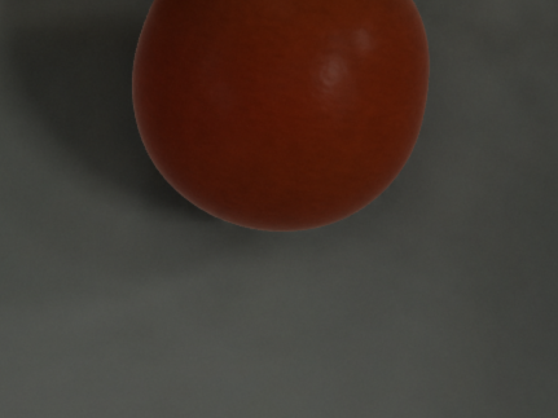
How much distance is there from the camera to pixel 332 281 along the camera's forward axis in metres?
0.611

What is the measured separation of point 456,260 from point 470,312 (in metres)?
0.015

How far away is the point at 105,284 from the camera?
61.0cm

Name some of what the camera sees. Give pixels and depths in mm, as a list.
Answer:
- round orange-red fruit [212, 55]: 554 mm

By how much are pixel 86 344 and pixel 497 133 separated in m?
0.125

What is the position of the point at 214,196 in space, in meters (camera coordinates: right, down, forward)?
(-0.016, -0.003, 0.569)

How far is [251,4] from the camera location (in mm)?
552

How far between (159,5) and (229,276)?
8.1 centimetres

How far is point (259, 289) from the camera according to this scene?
610mm

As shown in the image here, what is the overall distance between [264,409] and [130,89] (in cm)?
9.6

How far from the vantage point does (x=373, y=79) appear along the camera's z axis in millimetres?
556

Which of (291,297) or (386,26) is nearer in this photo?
(386,26)

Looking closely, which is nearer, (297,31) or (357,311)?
(297,31)

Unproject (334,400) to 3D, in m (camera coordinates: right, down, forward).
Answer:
(0.015, 0.050, 0.601)

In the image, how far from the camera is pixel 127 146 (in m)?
0.622

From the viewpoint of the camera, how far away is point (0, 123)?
0.623 metres

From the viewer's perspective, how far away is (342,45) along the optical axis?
0.552 meters
